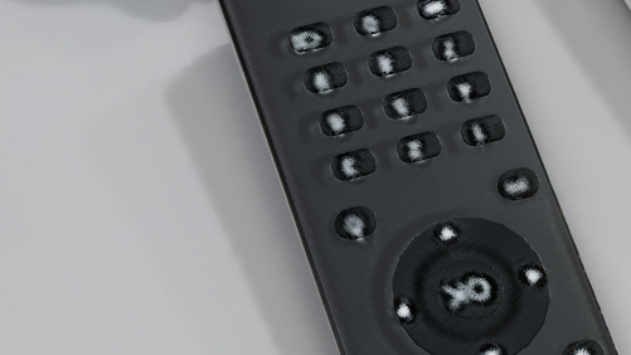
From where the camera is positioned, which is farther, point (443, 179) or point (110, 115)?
point (110, 115)

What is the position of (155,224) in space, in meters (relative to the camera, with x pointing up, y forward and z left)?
(-0.009, 0.435, 0.032)

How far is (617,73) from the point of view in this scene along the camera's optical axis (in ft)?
1.470

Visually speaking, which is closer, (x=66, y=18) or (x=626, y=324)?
(x=626, y=324)

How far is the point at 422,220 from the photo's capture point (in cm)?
41.2

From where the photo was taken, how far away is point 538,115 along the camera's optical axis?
0.444 meters

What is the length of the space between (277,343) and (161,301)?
24 millimetres

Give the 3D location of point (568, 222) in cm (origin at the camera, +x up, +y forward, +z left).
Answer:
(-0.9, 43.1, -4.9)

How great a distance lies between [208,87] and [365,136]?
0.151 feet

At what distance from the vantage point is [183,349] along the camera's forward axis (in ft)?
1.379

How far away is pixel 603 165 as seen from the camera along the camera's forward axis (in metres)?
0.437

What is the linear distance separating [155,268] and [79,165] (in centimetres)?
2.9

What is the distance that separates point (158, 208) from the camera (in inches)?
17.19

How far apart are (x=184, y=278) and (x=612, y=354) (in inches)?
3.33

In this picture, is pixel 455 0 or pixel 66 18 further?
pixel 66 18

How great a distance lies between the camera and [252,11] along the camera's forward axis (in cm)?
43.0

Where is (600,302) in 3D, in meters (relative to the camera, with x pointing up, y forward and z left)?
(-0.024, 0.422, -0.054)

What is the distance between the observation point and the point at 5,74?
0.455m

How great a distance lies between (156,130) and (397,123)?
5.4 cm

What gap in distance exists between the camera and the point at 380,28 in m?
0.428

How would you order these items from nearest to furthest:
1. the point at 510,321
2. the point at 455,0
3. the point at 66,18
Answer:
the point at 510,321
the point at 455,0
the point at 66,18

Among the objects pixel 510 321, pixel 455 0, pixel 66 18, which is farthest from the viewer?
pixel 66 18
